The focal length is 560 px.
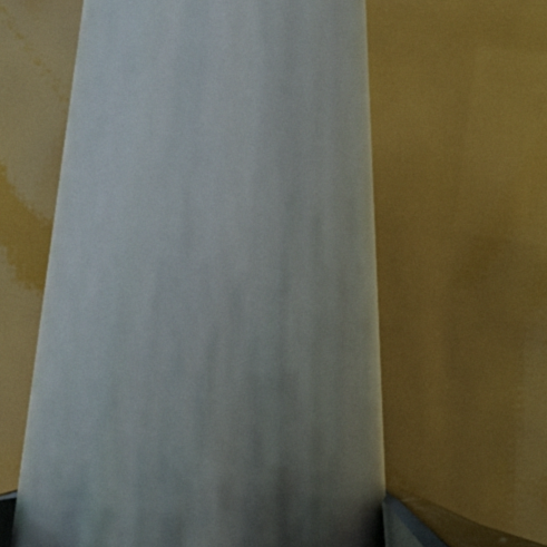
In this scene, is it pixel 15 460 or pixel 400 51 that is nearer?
pixel 15 460

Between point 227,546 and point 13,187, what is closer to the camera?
point 227,546

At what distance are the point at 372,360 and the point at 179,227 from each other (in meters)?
0.038

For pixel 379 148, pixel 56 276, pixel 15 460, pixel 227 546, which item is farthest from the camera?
pixel 379 148

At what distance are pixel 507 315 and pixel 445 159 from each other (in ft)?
0.222

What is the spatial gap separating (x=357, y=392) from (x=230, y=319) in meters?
0.024

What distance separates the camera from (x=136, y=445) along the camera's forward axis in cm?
7.4

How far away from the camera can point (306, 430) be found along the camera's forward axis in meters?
0.078

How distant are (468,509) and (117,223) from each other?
0.510 feet

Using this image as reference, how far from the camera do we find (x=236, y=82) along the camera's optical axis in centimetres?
9.0

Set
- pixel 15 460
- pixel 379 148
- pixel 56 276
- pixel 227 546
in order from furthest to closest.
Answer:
pixel 379 148
pixel 15 460
pixel 56 276
pixel 227 546

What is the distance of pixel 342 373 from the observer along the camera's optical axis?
85 mm

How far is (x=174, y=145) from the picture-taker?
87 millimetres

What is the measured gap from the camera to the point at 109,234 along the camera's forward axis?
8.6 centimetres

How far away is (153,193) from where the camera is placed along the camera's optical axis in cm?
8.5

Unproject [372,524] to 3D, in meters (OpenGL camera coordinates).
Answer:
(0.015, -0.038, -0.084)

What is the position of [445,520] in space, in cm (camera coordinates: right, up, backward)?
(2.1, -3.1, -6.8)

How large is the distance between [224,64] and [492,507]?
0.163 metres

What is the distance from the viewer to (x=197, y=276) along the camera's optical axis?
80 millimetres

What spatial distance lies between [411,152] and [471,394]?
0.325 ft

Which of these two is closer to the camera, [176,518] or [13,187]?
[176,518]

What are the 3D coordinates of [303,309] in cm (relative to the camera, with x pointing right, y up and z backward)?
(0.4, -0.5, -8.3)

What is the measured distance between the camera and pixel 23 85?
25.6 cm
